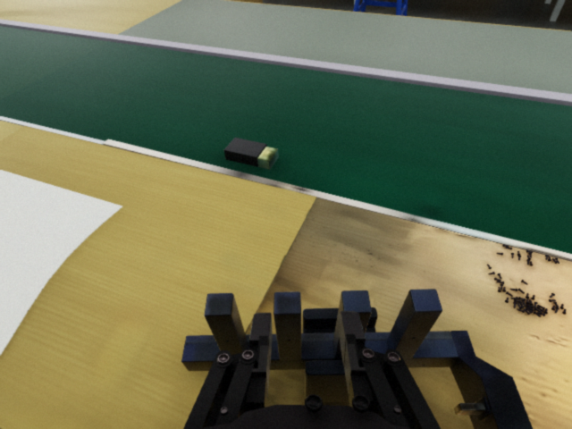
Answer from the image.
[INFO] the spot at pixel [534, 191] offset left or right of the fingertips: right 0.30 m
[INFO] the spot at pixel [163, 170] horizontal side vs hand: left
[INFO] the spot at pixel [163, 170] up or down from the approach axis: down
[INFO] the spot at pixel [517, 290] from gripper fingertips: 0.29 m
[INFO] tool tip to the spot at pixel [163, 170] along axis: 0.35 m
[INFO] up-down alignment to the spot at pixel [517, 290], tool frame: down 0.10 m
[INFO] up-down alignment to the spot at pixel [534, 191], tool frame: down 0.05 m
